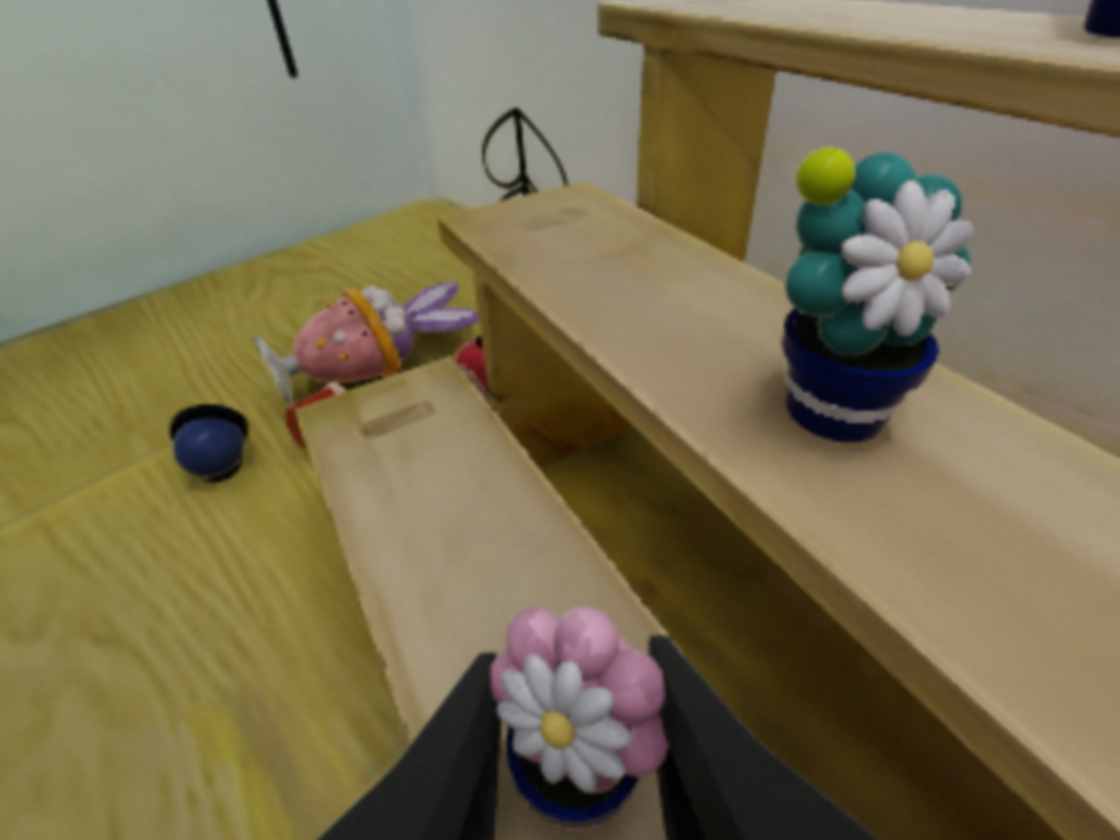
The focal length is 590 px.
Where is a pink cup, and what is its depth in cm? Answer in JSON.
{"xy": [346, 331], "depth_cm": 27.9}
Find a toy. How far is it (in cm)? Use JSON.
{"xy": [555, 707], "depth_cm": 8.4}
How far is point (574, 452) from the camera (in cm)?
25.8
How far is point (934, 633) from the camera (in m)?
0.080
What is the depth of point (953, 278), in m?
0.091
